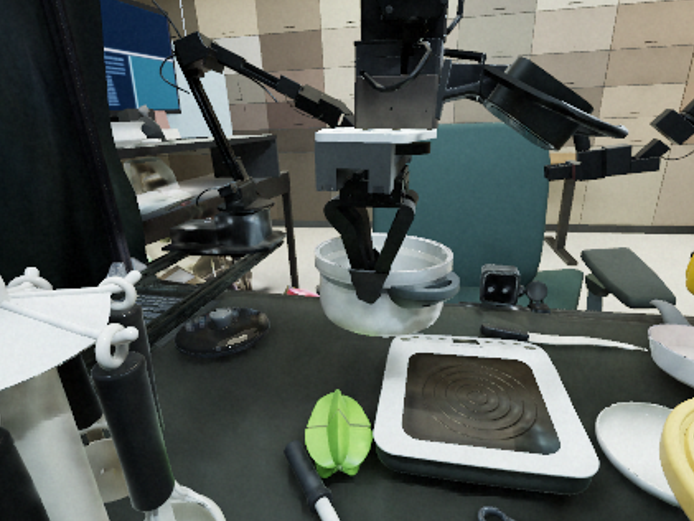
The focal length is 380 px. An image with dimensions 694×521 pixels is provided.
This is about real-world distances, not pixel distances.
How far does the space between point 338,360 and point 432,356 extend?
11.3cm

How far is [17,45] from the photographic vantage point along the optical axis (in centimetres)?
50.0

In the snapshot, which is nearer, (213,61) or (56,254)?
(56,254)

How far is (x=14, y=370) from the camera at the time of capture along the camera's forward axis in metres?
0.102

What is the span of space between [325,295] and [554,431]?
197mm

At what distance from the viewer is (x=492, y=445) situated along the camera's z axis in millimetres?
263

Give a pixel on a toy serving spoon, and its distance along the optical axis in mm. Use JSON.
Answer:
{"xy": [149, 495], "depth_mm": 129}

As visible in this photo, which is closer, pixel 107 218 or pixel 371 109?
pixel 371 109

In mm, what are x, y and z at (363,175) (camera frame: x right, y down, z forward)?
(11, -51, 228)

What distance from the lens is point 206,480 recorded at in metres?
0.289

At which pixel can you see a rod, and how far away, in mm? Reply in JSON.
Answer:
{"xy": [312, 492], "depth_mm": 257}

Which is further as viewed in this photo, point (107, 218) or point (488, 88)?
point (107, 218)

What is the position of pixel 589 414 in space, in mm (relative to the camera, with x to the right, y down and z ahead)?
(217, 137, 330)

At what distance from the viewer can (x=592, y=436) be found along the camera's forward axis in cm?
30.8

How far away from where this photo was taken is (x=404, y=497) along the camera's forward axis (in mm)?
267

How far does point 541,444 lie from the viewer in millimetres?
261

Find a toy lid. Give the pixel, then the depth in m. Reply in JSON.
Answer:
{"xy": [239, 325], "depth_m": 0.477}

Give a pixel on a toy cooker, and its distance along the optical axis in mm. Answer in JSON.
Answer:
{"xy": [434, 388], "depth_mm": 323}

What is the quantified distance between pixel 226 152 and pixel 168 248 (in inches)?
8.88

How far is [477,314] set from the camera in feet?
1.681

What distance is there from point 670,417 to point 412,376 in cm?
20.1
